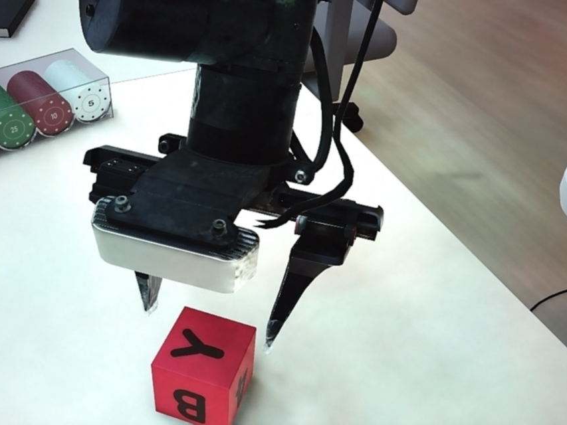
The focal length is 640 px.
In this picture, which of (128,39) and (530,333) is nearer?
(128,39)

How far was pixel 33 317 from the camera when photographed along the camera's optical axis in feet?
1.526

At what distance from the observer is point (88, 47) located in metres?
0.782

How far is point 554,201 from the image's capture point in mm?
1842

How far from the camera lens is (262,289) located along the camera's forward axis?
50.4 centimetres

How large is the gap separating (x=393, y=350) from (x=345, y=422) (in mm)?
72

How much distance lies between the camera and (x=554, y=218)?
1784mm

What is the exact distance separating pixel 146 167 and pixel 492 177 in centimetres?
169.1

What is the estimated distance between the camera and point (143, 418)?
0.412 meters

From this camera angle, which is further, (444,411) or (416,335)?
(416,335)

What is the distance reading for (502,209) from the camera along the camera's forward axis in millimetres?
1797

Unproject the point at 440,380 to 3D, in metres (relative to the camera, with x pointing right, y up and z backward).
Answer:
(0.109, -0.117, -0.452)

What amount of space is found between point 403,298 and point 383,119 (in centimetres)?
165.5

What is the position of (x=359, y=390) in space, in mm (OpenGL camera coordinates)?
(52, -121, -441)

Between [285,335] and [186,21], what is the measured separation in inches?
10.21

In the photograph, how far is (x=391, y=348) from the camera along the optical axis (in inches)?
18.51

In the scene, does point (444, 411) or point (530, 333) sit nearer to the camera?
point (444, 411)

